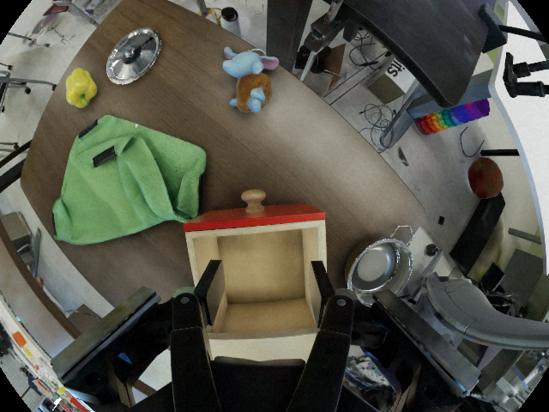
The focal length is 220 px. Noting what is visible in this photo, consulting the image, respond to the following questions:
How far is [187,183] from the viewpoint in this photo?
0.754 ft

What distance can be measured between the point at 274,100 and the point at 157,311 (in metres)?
0.242

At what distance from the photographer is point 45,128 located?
220mm

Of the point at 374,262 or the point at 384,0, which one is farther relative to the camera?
the point at 374,262

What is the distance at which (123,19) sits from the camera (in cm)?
20.2

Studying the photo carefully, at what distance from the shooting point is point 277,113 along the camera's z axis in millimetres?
244

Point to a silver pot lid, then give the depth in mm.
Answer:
[130, 68], 218 mm

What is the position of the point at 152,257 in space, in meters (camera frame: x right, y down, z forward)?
(-0.168, 0.071, 0.264)

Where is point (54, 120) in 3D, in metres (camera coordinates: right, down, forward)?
(-0.381, -0.148, 0.220)

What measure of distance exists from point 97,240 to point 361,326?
13.23 inches

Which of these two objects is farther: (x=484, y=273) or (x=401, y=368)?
(x=484, y=273)

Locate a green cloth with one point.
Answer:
[119,191]

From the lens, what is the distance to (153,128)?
0.238 m

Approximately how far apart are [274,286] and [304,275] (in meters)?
0.040

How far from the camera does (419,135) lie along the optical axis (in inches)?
36.89

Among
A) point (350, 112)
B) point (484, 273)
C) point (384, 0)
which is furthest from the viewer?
point (484, 273)

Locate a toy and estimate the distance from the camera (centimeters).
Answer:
[242,64], 19.9 centimeters

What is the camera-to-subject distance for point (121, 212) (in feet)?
0.806

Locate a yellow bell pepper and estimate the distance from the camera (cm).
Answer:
[77,88], 18.1 cm

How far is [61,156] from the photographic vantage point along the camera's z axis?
9.13 inches

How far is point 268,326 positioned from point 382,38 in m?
0.338
